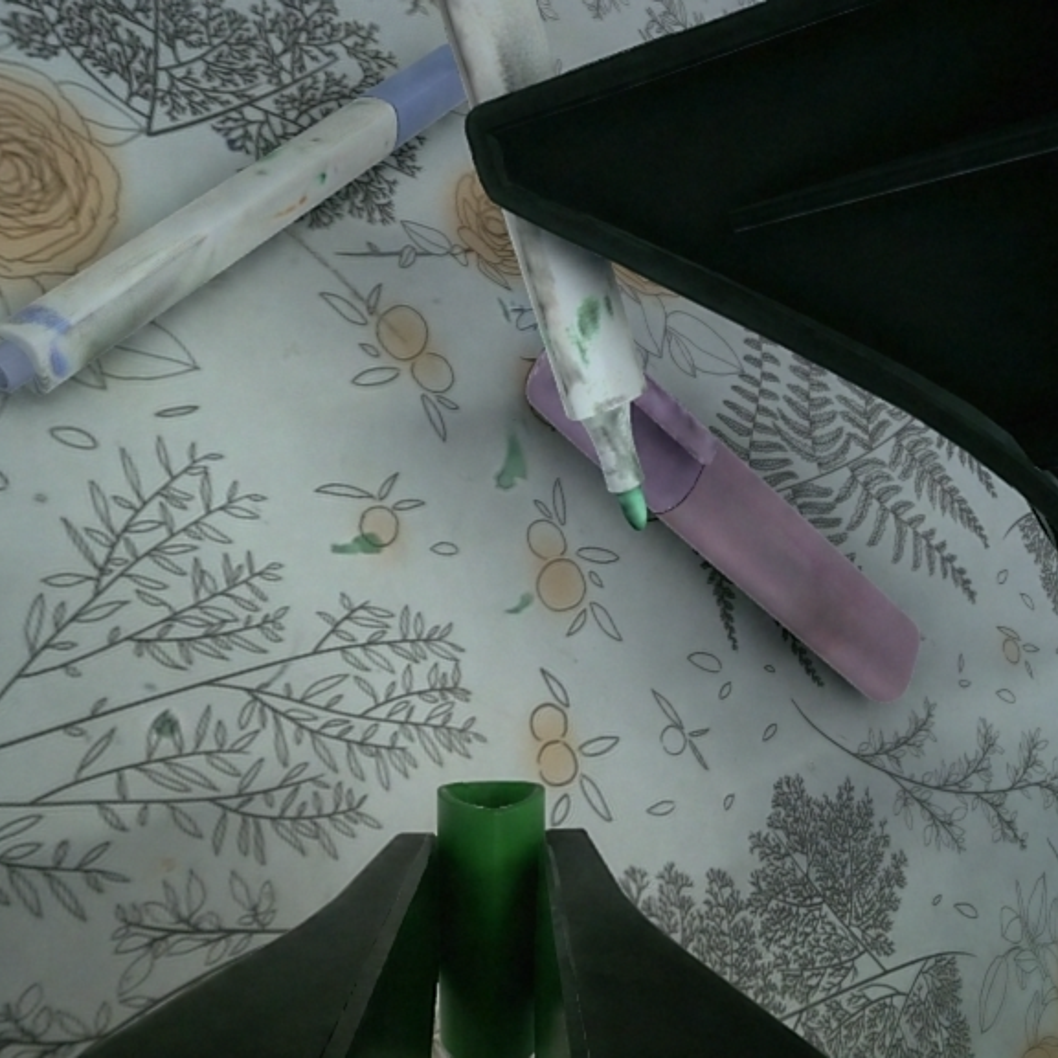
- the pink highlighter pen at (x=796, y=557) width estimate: 2.3 cm
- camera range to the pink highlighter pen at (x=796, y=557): 27.7 cm
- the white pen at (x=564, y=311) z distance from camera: 17.0 cm
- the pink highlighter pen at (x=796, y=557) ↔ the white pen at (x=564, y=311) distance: 12.5 cm
